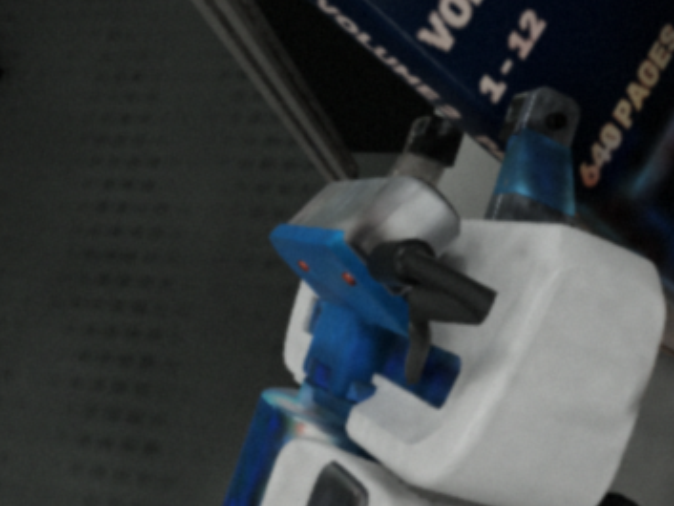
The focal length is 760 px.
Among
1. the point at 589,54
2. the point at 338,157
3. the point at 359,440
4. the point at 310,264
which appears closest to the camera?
the point at 359,440

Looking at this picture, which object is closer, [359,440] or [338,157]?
[359,440]

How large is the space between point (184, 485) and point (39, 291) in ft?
1.847

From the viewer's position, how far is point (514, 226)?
7.79 inches

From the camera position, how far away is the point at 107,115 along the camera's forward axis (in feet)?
5.927

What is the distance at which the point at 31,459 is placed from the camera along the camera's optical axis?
155.8 cm

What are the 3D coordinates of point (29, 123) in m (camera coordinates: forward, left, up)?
(1.872, 0.729, 0.309)

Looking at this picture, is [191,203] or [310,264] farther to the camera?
[191,203]

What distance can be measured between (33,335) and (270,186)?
595 millimetres

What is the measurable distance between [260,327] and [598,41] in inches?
49.97

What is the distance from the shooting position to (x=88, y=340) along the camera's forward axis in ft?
5.289

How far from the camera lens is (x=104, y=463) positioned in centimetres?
150.6

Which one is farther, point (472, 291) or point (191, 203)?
point (191, 203)

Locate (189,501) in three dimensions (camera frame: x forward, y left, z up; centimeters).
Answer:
(142.5, 27.0, -45.9)

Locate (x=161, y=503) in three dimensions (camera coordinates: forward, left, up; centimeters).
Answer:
(144.1, 32.6, -46.7)

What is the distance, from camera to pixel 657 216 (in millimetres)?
289

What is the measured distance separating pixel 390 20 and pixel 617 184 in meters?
0.107

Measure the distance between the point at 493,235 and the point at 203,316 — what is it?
138.6cm

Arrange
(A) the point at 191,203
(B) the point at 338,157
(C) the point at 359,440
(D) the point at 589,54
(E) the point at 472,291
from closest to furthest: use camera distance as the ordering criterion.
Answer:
(E) the point at 472,291 < (C) the point at 359,440 < (D) the point at 589,54 < (B) the point at 338,157 < (A) the point at 191,203

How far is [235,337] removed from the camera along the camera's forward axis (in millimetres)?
1511

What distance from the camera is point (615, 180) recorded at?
28.2 cm

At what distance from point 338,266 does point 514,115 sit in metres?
0.077

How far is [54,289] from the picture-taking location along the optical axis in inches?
66.28
